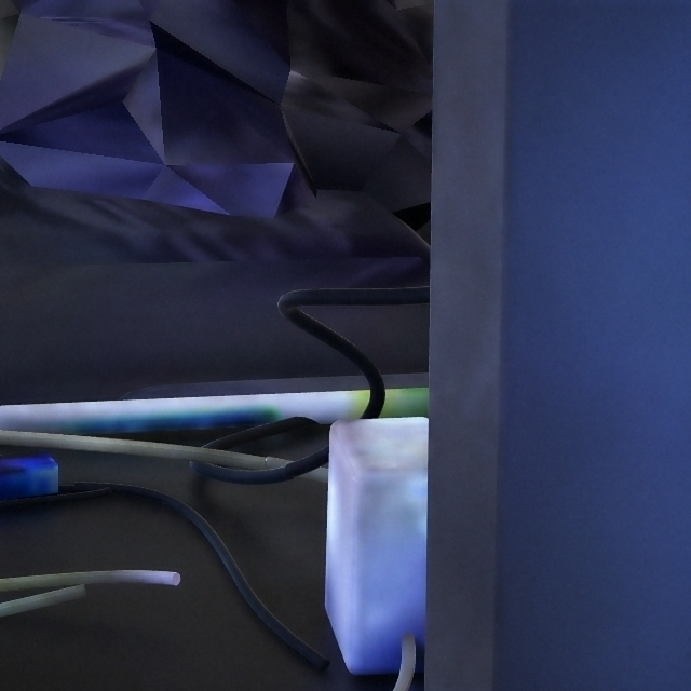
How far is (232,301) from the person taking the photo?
1.92 metres

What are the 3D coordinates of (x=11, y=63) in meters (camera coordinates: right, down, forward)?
(-0.254, -0.215, 2.096)

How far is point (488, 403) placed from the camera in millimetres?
264

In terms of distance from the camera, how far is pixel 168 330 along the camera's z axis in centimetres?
191.6

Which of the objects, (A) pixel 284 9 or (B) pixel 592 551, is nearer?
(B) pixel 592 551

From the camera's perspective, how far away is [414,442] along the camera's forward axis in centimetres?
68.7

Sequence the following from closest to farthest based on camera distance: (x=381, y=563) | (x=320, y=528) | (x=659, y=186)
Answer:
1. (x=659, y=186)
2. (x=381, y=563)
3. (x=320, y=528)

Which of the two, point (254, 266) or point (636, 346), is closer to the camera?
point (636, 346)

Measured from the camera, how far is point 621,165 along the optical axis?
245 millimetres

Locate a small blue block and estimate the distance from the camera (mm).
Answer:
(22, 479), 788 mm

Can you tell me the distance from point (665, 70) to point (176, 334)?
1685 millimetres

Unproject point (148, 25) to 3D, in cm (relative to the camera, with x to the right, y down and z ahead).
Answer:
(-15.2, -24.7, 212.8)

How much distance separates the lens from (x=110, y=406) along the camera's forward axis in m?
0.84

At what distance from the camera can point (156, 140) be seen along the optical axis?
6.667ft

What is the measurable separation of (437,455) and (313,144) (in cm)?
183.0

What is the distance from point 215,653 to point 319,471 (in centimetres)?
10.8

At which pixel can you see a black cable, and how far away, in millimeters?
[298,297], 676 millimeters

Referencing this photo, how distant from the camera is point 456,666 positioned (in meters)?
0.28

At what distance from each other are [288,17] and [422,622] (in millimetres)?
1528
